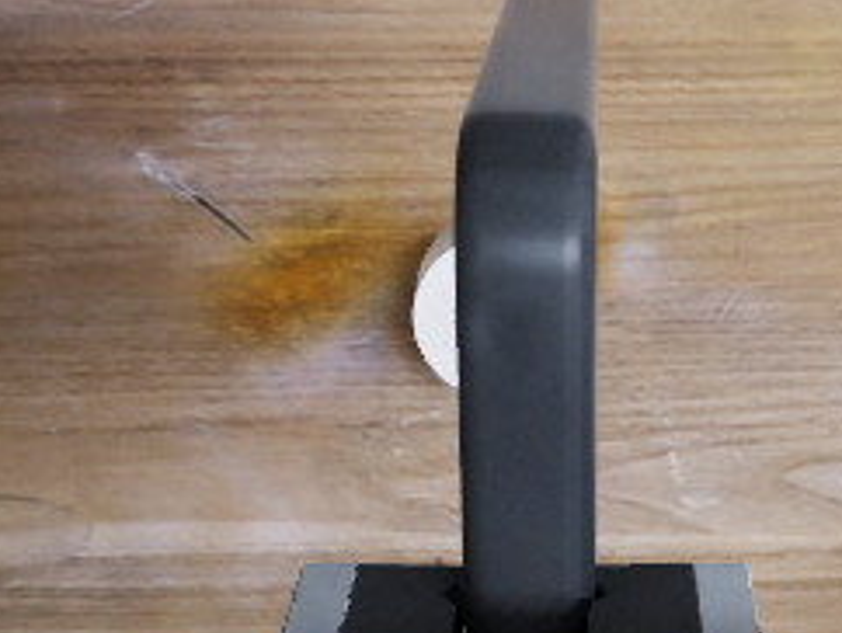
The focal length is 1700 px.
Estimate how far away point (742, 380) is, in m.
0.554
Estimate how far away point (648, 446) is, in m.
0.562
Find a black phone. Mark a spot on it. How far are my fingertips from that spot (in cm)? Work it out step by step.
Where the fingertips would meet: at (528, 621), depth ≈ 16.2 cm
Black phone: at (506, 224), depth ≈ 13.6 cm
Ahead = object depth - fingertip depth = 13.6 - 16.2 = -2.6 cm
Right of the fingertips ≈ -0.1 cm
Down from the fingertips ≈ -3.4 cm
Distance = sqrt(ahead^2 + right^2 + down^2) = sqrt((-2.6)^2 + (-0.1)^2 + (-3.4)^2) = 4.3 cm
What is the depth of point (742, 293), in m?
0.541
